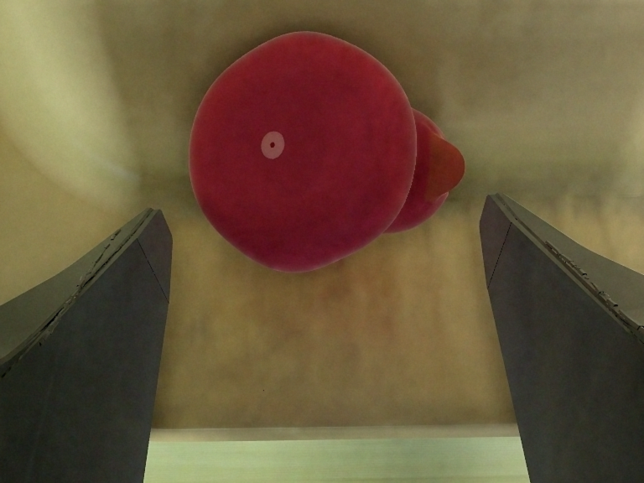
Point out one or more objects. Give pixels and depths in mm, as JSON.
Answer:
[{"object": "red duck", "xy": [324, 111], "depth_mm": 131}]

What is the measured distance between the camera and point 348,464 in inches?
11.22

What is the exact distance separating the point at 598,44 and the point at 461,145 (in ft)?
0.12

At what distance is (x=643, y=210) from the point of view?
0.18 meters

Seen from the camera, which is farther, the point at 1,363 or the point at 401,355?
the point at 401,355

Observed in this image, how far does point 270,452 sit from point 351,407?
13.7 centimetres

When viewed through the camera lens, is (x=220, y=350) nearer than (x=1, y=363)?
No

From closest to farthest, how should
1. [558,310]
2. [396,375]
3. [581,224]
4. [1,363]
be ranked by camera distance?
[1,363] < [558,310] < [396,375] < [581,224]

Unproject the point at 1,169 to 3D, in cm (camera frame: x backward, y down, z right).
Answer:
(-15.6, -1.5, -6.6)

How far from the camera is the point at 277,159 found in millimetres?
137

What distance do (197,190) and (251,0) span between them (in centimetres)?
3.8

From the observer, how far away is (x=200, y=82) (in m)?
0.16

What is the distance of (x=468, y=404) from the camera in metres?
0.15

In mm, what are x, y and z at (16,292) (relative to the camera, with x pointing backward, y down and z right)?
(-151, 10, -61)

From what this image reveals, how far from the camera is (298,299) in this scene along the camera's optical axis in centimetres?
16.7

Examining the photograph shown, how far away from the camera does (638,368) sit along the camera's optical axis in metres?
0.08

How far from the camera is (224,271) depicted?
17.2 centimetres

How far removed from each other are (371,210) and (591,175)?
0.246ft
